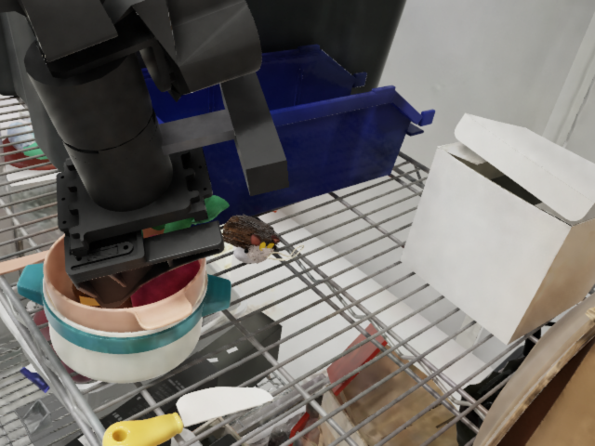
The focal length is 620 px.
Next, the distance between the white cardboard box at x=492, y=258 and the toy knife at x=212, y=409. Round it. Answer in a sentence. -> The distance from the white cardboard box at x=492, y=258 to the toy knife at x=212, y=409 is 28 cm.
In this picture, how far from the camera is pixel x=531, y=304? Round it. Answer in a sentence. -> The distance from the camera to pixel x=531, y=304 is 54 cm.
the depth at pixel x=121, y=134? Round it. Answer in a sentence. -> From the viewpoint of this photo, pixel x=121, y=134 is 34 cm away.
